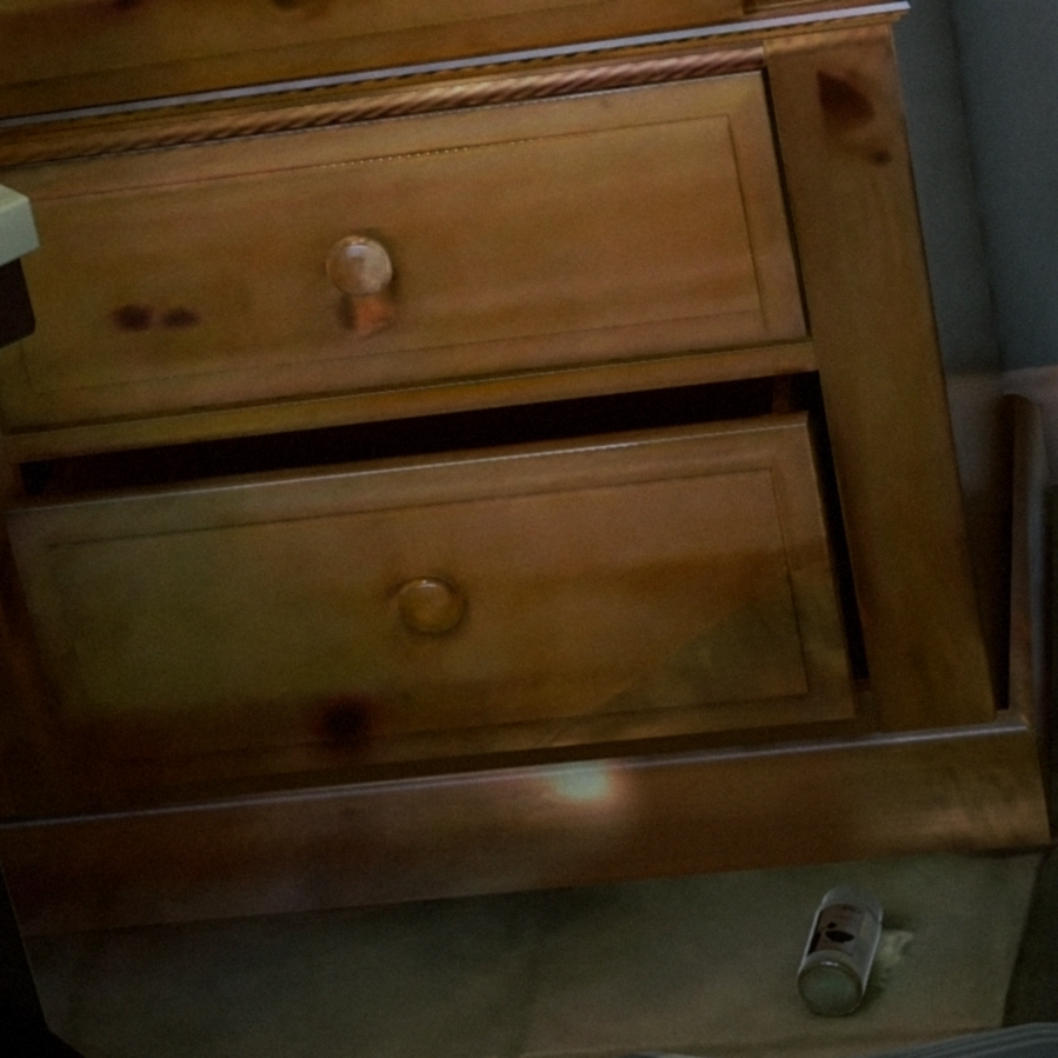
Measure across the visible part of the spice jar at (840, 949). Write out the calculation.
Physical span ≈ 4.2 cm
Opposite edges: (808, 940), (871, 959)
Apparent span = √((871 - 808)² + (959 - 940)²) = 66 px
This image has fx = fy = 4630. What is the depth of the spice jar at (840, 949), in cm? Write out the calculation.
Distance from the camera = focal length × physical span / apparent span = 4630 × 4.2 / 66 = 294.6 cm
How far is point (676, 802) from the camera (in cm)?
309.9
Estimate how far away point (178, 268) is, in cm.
295.9
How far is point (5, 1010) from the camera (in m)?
2.846
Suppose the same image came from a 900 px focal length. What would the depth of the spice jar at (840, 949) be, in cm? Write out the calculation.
Distance from the camera = focal length × physical span / apparent span = 900 × 4.2 / 66 = 57.3 cm
